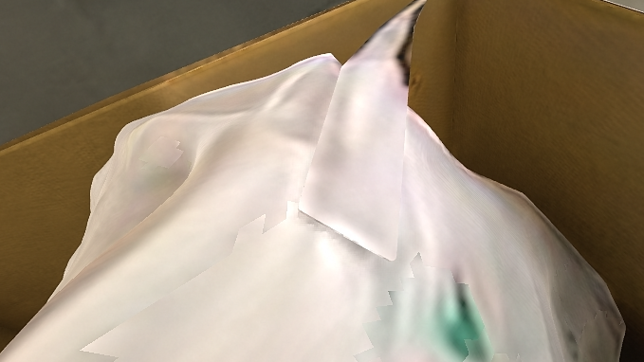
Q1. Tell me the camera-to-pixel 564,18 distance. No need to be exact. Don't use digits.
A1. four inches

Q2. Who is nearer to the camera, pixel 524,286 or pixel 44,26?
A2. pixel 524,286

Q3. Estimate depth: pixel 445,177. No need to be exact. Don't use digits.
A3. three inches

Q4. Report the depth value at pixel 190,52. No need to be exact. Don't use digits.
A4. eleven inches

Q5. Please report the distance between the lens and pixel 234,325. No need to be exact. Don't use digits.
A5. one inch

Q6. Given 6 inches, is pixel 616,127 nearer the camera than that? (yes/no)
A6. yes

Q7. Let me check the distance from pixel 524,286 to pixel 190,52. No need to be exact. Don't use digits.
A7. twelve inches

